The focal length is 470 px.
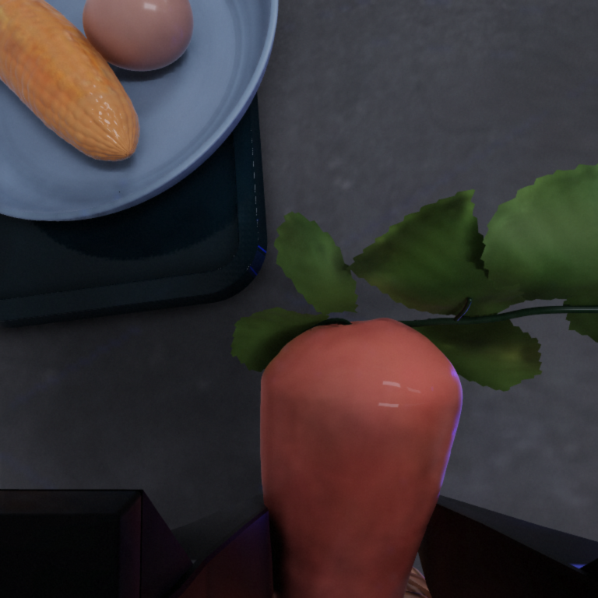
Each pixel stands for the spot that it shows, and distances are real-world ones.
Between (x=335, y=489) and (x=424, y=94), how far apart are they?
0.208 meters

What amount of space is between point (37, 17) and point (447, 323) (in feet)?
0.766

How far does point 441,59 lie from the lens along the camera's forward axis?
233mm

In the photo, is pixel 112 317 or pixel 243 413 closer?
pixel 243 413

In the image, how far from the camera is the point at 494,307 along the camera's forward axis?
0.298 feet

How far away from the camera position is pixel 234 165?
0.232 m

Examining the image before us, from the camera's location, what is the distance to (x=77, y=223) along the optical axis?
0.245m

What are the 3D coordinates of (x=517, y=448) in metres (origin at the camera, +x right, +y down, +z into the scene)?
(0.088, 0.061, 0.189)

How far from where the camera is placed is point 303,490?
8.4 cm

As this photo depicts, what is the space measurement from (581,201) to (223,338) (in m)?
0.172

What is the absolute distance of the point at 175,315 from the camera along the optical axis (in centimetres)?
22.9

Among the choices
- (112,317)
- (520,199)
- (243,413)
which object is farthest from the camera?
(112,317)

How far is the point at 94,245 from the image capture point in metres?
0.240

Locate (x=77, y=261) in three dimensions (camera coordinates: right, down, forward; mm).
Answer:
(-114, -19, 240)

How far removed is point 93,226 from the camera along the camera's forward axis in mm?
243

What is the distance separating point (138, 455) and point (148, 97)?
18.0 centimetres

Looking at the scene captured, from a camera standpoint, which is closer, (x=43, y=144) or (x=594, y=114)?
(x=594, y=114)
